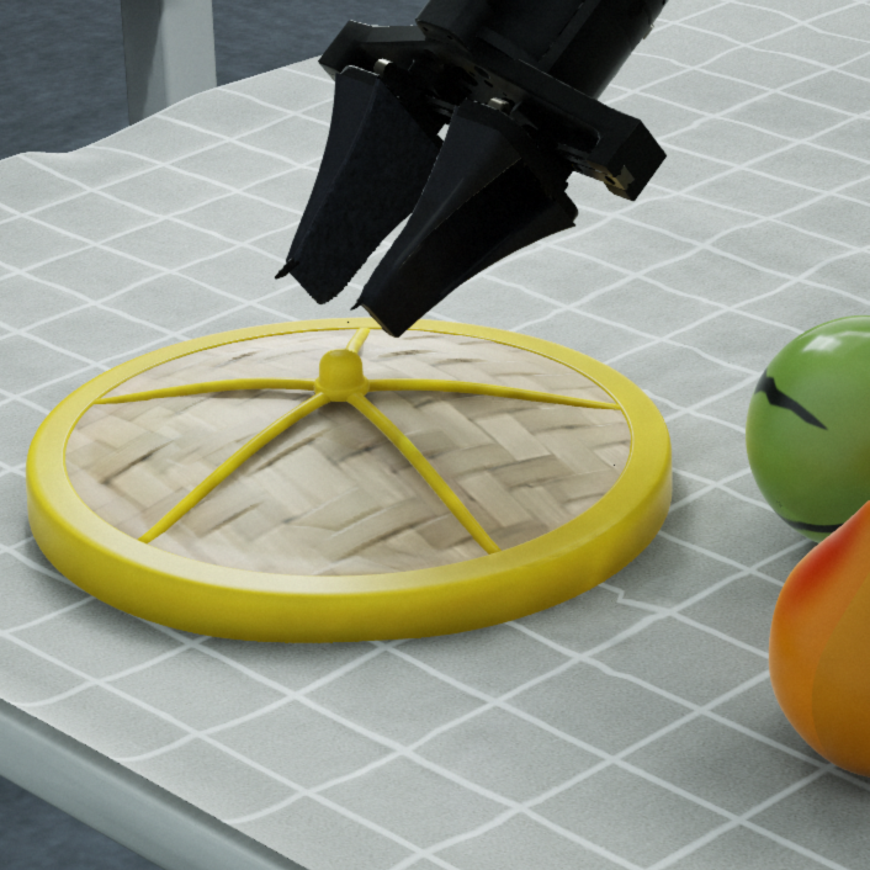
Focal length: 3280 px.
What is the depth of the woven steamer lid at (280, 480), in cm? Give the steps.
True span ≈ 21.3 cm
Edges: (25, 480), (671, 480)
Span in the image = 671 − 25 = 646 px
Depth = focal length × true span / span in the image = 3280 × 21.3 / 646 = 108.1 cm
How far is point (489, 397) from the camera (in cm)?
110.2
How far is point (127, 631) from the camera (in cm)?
103.2
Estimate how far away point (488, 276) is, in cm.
126.7
